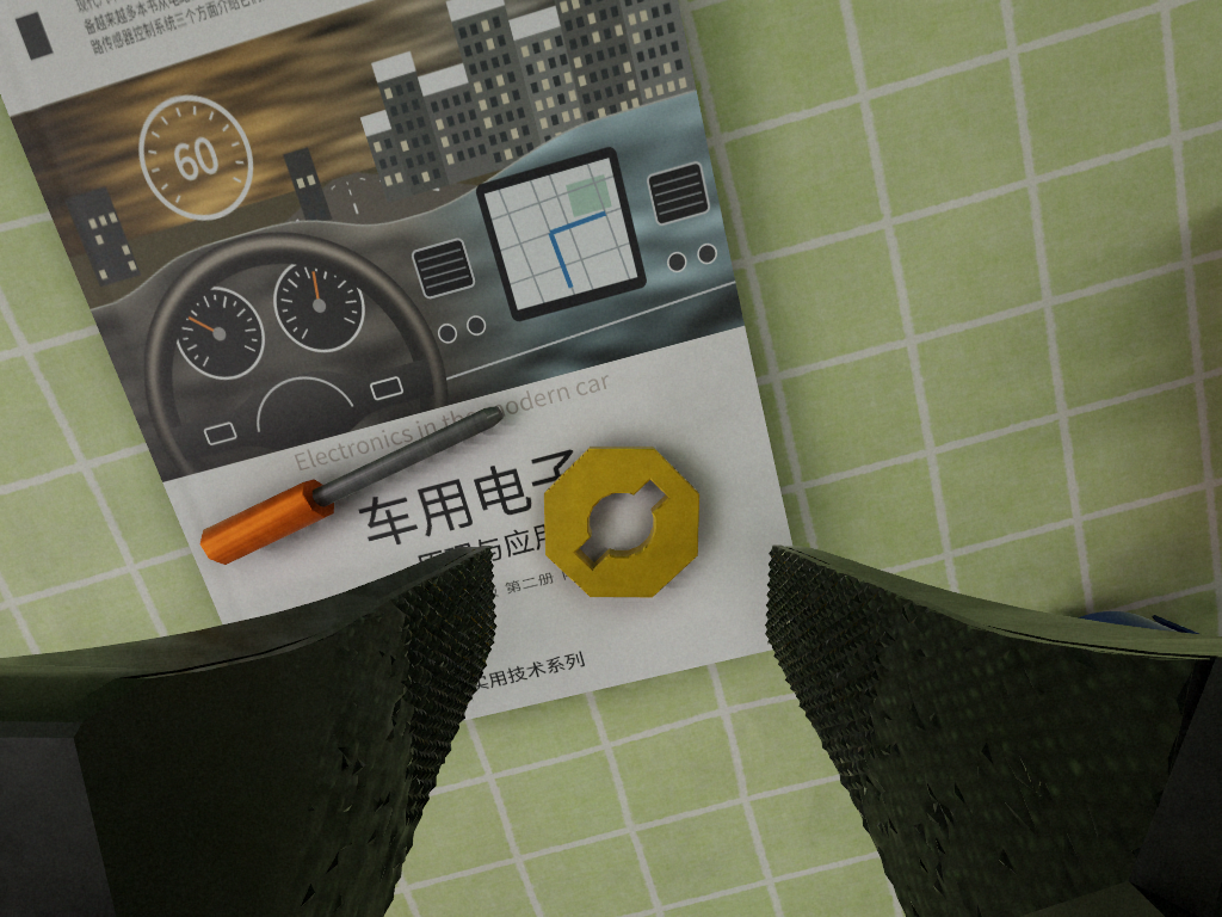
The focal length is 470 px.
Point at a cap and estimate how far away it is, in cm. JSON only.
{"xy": [656, 557], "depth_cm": 14.1}
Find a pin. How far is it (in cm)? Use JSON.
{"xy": [267, 527], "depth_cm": 13.5}
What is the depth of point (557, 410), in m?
0.142
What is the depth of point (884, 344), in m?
0.159
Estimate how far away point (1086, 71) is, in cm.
14.7
